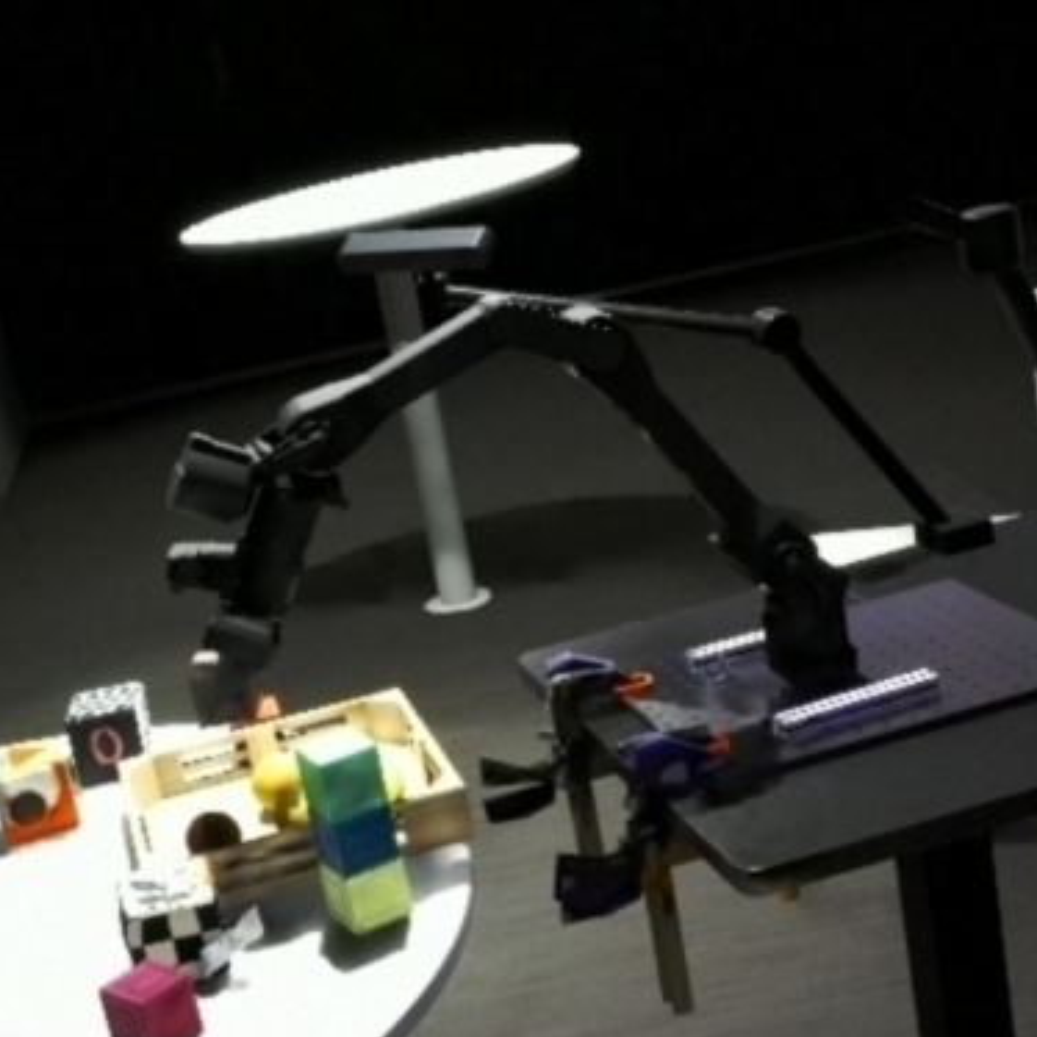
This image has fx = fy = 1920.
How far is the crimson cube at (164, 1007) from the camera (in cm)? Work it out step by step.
True span ≈ 7.2 cm
Opposite edges: (108, 1024), (196, 998)
Span in the image = sqrt((196 - 108)^2 + (1024 - 998)^2) = 92 px
Depth = focal length * true span / span in the image = 1920 * 7.2 / 92 = 150.3 cm
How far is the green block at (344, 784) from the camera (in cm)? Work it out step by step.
True span ≈ 7.0 cm
Opposite edges: (328, 735), (354, 814)
Span in the image = sqrt((354 - 328)^2 + (814 - 735)^2) = 83 px
Depth = focal length * true span / span in the image = 1920 * 7.0 / 83 = 161.9 cm
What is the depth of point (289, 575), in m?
1.658
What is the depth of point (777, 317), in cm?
195.7
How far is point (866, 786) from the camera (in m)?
1.597
